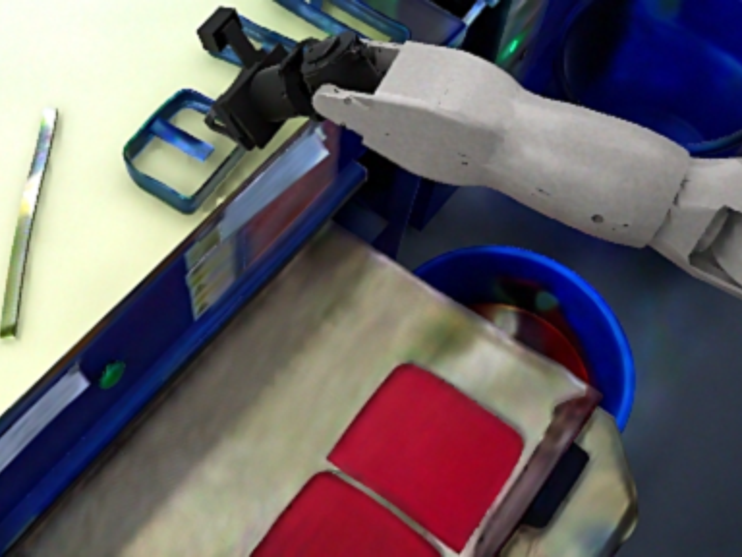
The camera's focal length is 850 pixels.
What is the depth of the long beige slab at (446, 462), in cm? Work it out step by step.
True size ≈ 22.1 cm
Opposite edges: (365, 406), (496, 498)
Size in pixels = √((496 − 365)² + (498 − 406)²) = 160 px
Depth = focal length × true size ÷ size in pixels = 850 × 22.1 ÷ 160 = 117.4 cm
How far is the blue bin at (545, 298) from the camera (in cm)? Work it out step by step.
True size ≈ 44.0 cm
Opposite edges: (461, 247), (635, 381)
Size in pixels = √((635 − 461)² + (381 − 247)²) = 220 px
Depth = focal length × true size ÷ size in pixels = 850 × 44.0 ÷ 220 = 170.0 cm
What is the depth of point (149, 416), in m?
1.206
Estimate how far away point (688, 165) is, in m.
0.739
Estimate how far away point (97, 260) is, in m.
0.919
